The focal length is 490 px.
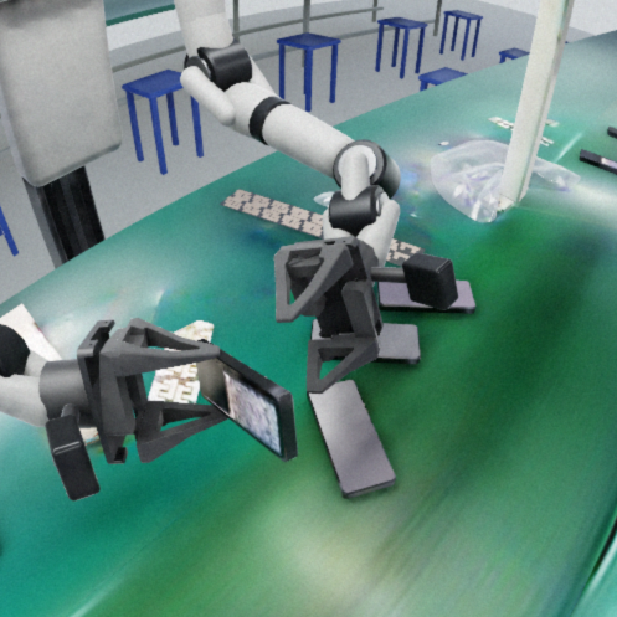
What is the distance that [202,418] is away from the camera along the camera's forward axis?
1.232 feet

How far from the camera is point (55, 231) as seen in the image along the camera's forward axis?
0.806 metres

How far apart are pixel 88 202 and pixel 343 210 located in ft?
1.837

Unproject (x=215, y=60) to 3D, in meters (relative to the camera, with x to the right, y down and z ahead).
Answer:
(-0.128, -0.325, 0.576)

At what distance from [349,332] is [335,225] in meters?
0.112

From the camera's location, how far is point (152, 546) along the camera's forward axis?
38.6 centimetres

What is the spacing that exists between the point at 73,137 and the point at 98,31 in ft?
0.510

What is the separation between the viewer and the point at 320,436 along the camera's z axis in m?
0.465

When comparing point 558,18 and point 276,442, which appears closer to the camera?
point 276,442

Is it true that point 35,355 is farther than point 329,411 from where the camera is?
No

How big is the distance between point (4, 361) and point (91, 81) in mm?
455

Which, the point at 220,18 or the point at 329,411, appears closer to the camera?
the point at 329,411

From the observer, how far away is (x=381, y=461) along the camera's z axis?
43.7cm

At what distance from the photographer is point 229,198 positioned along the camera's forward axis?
0.776 metres

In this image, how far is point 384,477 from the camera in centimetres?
42.5

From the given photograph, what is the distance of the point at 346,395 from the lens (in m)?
0.492

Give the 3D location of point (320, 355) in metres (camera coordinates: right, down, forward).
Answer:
(0.011, 0.044, 0.452)
